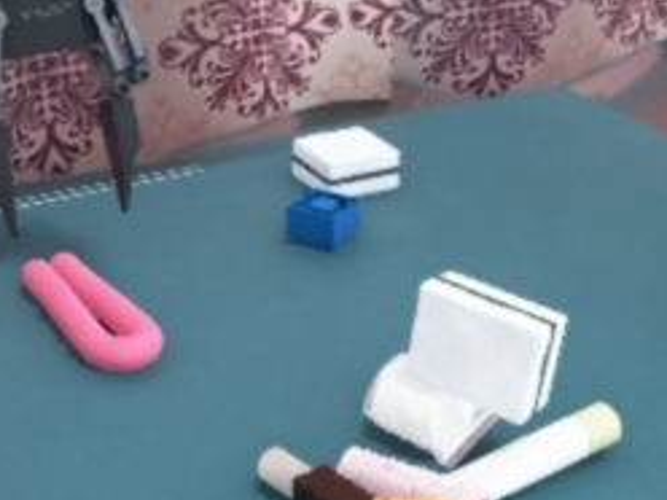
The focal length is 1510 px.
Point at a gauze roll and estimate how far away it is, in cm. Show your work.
Location: (423, 418)
Edge pixels: (374, 376), (473, 445)
Size in pixels = sqrt((473 - 374)**2 + (445 - 376)**2) = 121 px
Real size ~ 5.5 cm
Distance from the camera = focal length * real size / size in pixels = 1510 * 5.5 / 121 = 68.6 cm
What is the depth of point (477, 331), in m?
0.642
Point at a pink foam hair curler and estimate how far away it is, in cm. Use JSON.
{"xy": [138, 348], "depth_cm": 74.4}
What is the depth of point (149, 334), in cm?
75.3
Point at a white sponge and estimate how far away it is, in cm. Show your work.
Location: (482, 326)
Edge pixels: (414, 320), (553, 374)
Size in pixels = sqrt((553 - 414)**2 + (374 - 320)**2) = 149 px
Real size ~ 6.4 cm
Distance from the camera = focal length * real size / size in pixels = 1510 * 6.4 / 149 = 64.9 cm
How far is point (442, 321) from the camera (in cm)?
65.1
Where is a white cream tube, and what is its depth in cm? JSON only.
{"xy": [560, 447], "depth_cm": 65.8}
